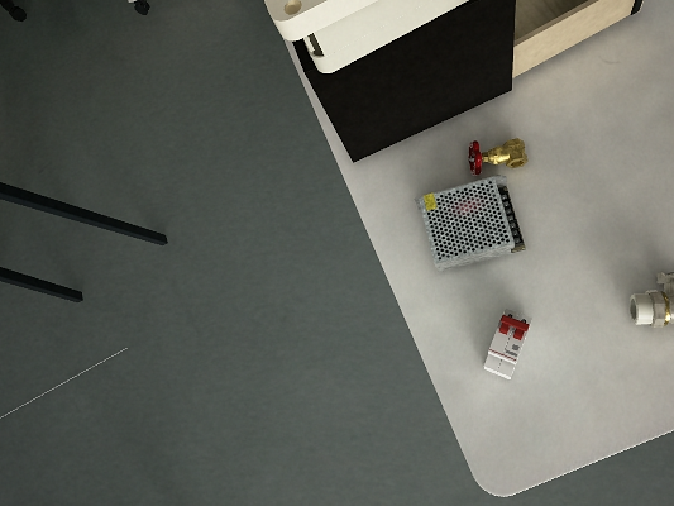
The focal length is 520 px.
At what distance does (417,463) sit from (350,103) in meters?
1.010

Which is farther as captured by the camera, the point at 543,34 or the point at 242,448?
the point at 242,448

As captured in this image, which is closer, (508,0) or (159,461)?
(508,0)

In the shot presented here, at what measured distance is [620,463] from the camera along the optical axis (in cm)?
120.7

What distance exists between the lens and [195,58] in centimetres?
199.1

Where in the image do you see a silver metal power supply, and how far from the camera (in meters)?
[467, 215], 0.684 meters

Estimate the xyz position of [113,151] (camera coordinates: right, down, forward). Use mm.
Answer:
(-835, -381, 1969)

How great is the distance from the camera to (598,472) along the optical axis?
121.4 cm

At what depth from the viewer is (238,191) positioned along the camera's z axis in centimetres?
175.4

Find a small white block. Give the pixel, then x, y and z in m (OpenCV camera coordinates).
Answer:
[497,356], at (0.190, 0.122, 0.602)

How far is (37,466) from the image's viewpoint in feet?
5.455

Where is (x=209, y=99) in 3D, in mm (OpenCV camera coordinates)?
(-466, -563, 1911)

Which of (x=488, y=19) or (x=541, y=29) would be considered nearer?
(x=488, y=19)

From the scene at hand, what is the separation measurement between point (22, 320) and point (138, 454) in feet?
2.242

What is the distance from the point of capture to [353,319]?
1.505 metres

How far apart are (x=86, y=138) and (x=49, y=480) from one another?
1.209 m

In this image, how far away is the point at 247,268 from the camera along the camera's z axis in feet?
5.434

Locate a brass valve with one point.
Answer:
(511, 148)

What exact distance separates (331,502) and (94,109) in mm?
1689

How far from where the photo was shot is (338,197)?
5.373 feet
